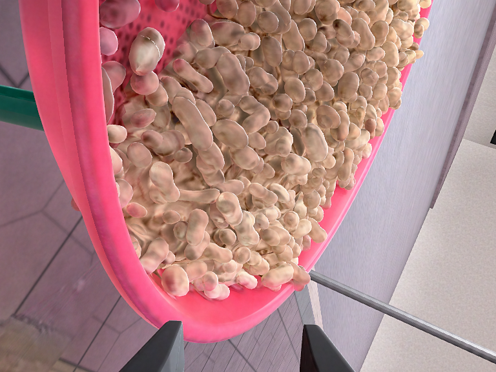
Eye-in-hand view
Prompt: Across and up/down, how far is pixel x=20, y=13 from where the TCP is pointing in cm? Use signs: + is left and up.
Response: [+8.1, +4.6]

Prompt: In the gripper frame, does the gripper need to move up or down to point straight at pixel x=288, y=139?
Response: down

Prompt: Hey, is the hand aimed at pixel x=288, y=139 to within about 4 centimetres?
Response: no

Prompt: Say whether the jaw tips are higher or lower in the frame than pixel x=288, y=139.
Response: lower

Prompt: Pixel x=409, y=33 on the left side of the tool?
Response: no

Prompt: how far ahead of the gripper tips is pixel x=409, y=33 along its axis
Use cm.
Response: 36.7

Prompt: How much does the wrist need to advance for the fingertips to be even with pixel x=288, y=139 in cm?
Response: 23.1

